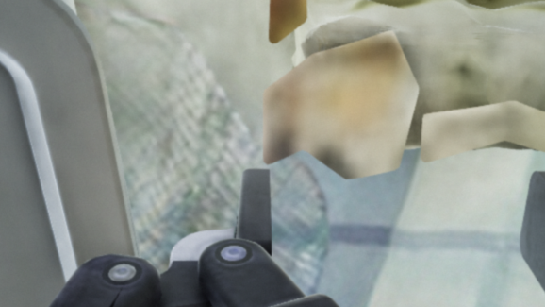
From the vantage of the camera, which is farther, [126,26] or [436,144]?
[126,26]

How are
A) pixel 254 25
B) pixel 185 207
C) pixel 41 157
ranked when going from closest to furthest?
pixel 41 157 < pixel 254 25 < pixel 185 207

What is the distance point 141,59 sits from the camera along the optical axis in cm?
30.2

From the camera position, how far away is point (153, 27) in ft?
0.97

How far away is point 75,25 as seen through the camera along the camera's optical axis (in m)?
0.17

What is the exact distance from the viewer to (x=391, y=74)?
0.730 ft

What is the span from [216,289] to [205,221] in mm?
233

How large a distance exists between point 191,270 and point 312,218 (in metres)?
0.22

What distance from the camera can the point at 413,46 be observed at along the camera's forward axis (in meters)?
0.23

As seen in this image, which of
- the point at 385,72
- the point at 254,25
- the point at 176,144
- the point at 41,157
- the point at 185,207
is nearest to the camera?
the point at 41,157

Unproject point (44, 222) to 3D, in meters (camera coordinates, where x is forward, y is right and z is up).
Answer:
(0.203, -0.065, -0.020)

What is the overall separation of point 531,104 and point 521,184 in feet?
0.30

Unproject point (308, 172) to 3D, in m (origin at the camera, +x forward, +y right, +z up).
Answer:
(0.333, 0.017, -0.009)

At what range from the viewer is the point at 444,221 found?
33.9 centimetres

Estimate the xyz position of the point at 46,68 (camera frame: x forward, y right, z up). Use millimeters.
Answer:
(170, -54, 20)

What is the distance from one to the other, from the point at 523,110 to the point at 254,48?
0.12 meters

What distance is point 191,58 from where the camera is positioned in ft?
0.99

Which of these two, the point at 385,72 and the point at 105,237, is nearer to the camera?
the point at 105,237

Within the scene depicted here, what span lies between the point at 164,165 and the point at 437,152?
138 millimetres

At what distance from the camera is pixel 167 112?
313 mm

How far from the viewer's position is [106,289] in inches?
4.38

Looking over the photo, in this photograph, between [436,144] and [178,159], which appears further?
[178,159]

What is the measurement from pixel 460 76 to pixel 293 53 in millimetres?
78
